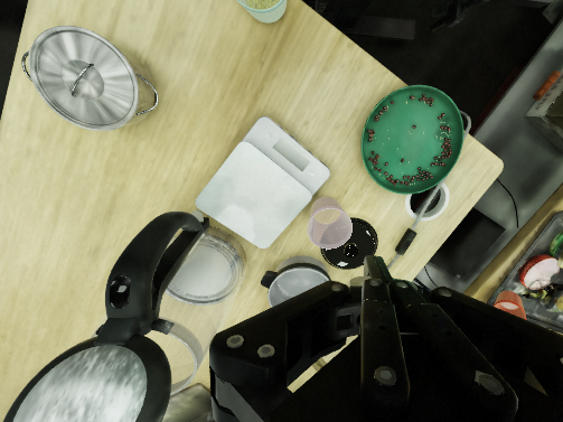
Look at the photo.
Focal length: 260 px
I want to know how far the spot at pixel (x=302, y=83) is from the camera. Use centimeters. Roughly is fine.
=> 42 cm
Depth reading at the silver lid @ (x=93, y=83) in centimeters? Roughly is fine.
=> 40 cm
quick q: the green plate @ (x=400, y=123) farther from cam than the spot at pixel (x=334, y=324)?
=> yes
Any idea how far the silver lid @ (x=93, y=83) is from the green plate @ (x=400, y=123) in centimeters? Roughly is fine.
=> 44 cm
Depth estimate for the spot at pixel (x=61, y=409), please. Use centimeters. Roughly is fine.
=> 27 cm
